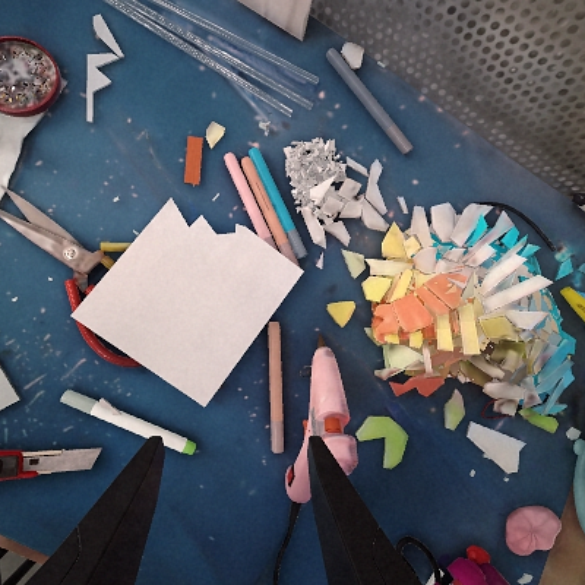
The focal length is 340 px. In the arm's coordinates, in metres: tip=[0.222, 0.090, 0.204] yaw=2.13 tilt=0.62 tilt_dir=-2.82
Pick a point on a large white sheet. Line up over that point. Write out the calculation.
Large white sheet: pixel (204, 302)
Spot straight below the gripper: (215, 375)
Error right in the image ≈ -0.010 m
Error up in the image ≈ 0.063 m
Image right, in the arm's axes = (cos(yaw), sin(yaw)) = (cos(2.13), sin(2.13)) = (-0.531, 0.848)
Image up, in the arm's axes = (-sin(yaw), cos(yaw)) = (-0.848, -0.531)
Move = error right × image right + error up × image up = -0.010 × (-0.531, 0.848) + 0.063 × (-0.848, -0.531) = (-0.048, -0.042) m
New position = tip + move = (0.222, 0.090) + (-0.048, -0.042) = (0.174, 0.048) m
Distance to move = √((-0.048)² + (-0.042)²) = 0.064 m
Lined up before the move (within 0.02 m)? 0.064 ≥ 0.02, so no
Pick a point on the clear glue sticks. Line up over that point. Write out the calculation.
Clear glue sticks: pixel (243, 46)
Spot straight below the gripper: (215, 375)
Error right in the image ≈ 0.027 m
Error up in the image ≈ 0.332 m
Image right, in the arm's axes = (cos(yaw), sin(yaw)) = (cos(2.13), sin(2.13)) = (-0.531, 0.848)
Image up, in the arm's axes = (-sin(yaw), cos(yaw)) = (-0.848, -0.531)
Move = error right × image right + error up × image up = 0.027 × (-0.531, 0.848) + 0.332 × (-0.848, -0.531) = (-0.296, -0.153) m
New position = tip + move = (0.222, 0.090) + (-0.296, -0.153) = (-0.074, -0.063) m
Distance to move = √((-0.296)² + (-0.153)²) = 0.333 m
Lined up before the move (within 0.02 m)? 0.333 ≥ 0.02, so no
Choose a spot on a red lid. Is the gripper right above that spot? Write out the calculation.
Red lid: pixel (2, 76)
Spot straight below the gripper: (215, 375)
Error right in the image ≈ -0.195 m
Error up in the image ≈ 0.269 m
Image right, in the arm's axes = (cos(yaw), sin(yaw)) = (cos(2.13), sin(2.13)) = (-0.531, 0.848)
Image up, in the arm's axes = (-sin(yaw), cos(yaw)) = (-0.848, -0.531)
Move = error right × image right + error up × image up = -0.195 × (-0.531, 0.848) + 0.269 × (-0.848, -0.531) = (-0.125, -0.308) m
New position = tip + move = (0.222, 0.090) + (-0.125, -0.308) = (0.097, -0.218) m
Distance to move = √((-0.125)² + (-0.308)²) = 0.332 m
Lined up (within 0.02 m)? 0.332 ≥ 0.02, so no
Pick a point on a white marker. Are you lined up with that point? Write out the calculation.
White marker: pixel (116, 416)
Spot straight below the gripper: (215, 375)
Error right in the image ≈ -0.085 m
Error up in the image ≈ -0.035 m
Image right, in the arm's axes = (cos(yaw), sin(yaw)) = (cos(2.13), sin(2.13)) = (-0.531, 0.848)
Image up, in the arm's axes = (-sin(yaw), cos(yaw)) = (-0.848, -0.531)
Move = error right × image right + error up × image up = -0.085 × (-0.531, 0.848) + (-0.035) × (-0.848, -0.531) = (0.075, -0.053) m
New position = tip + move = (0.222, 0.090) + (0.075, -0.053) = (0.297, 0.037) m
Distance to move = √(0.075² + (-0.053)²) = 0.092 m
Lined up (within 0.02 m)? 0.092 ≥ 0.02, so no
